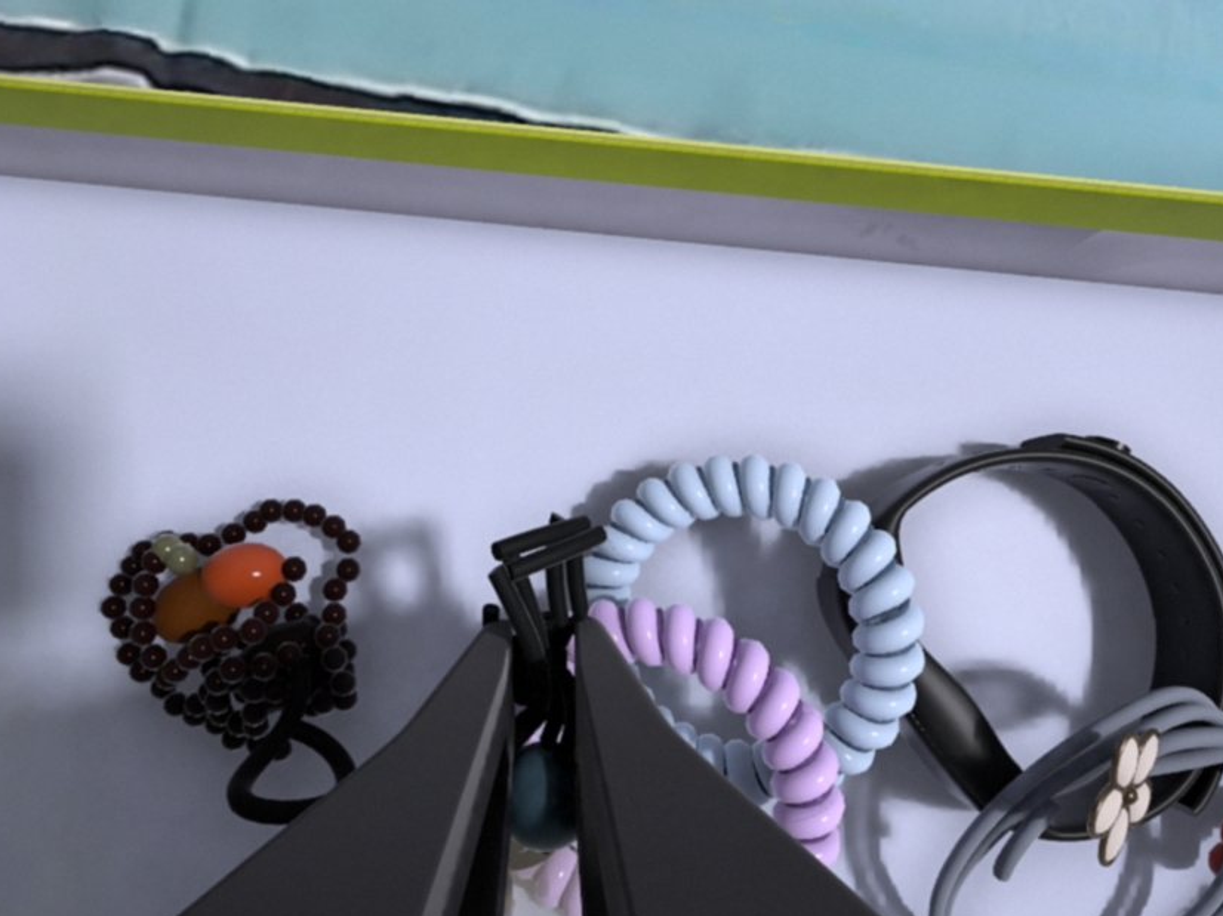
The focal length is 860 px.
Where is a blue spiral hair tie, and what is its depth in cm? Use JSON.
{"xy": [751, 490], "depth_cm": 12.5}
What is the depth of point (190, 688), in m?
0.142
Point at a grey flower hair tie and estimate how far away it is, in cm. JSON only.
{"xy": [1114, 805], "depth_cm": 10.9}
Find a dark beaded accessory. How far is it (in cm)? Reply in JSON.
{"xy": [311, 669], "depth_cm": 13.2}
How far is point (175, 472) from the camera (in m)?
0.145
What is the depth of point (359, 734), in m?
0.142
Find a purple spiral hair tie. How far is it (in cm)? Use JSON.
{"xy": [806, 756], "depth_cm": 11.4}
